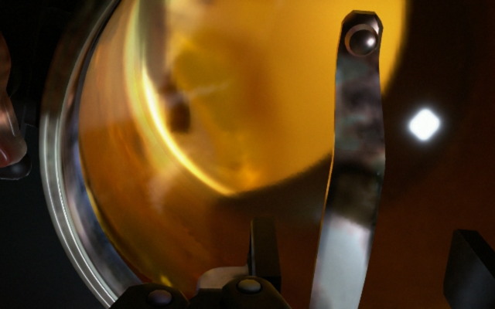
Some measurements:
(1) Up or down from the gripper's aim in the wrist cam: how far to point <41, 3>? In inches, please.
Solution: 2.8 in up
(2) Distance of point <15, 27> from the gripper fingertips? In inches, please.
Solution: approx. 5.3 in
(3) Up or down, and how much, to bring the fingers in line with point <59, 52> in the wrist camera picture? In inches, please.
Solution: 2.1 in up
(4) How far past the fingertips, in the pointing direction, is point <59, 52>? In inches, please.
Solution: approx. 1.5 in
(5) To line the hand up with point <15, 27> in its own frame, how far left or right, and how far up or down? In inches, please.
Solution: 4.4 in left, 2.4 in up
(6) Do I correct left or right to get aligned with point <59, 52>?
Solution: left
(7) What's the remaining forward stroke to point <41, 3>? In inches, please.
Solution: approx. 1.5 in
